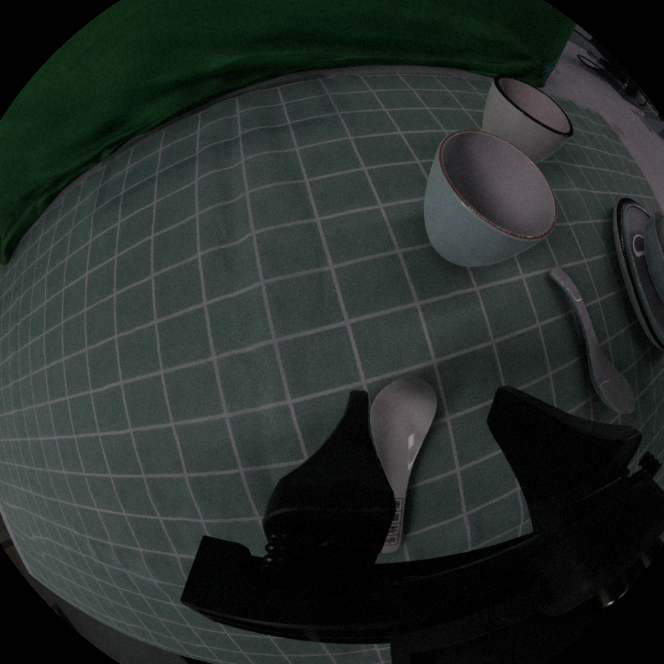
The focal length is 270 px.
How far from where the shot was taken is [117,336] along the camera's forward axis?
17.7 cm

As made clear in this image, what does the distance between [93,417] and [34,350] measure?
0.15 meters

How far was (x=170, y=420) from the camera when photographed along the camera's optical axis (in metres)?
0.17

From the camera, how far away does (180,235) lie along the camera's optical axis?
185 millimetres

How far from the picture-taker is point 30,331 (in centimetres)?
18.5

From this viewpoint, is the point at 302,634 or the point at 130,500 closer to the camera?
the point at 302,634

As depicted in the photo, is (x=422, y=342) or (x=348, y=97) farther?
(x=348, y=97)

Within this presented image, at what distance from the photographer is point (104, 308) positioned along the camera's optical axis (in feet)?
0.59

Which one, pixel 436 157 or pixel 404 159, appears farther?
pixel 404 159

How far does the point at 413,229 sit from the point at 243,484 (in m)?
0.21

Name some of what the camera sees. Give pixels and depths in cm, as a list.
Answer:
- plain white spoon [614, 397]: 13.5 cm

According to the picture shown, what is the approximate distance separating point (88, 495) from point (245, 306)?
0.853 feet

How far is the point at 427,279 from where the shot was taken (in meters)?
0.17

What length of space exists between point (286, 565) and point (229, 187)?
0.23m

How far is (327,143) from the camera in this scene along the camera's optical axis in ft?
0.63

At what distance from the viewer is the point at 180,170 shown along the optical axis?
0.20 m

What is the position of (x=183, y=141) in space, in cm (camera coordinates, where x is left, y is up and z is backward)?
(15.3, 19.6, -20.2)

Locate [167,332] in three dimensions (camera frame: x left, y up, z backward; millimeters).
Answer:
(121, -1, -175)
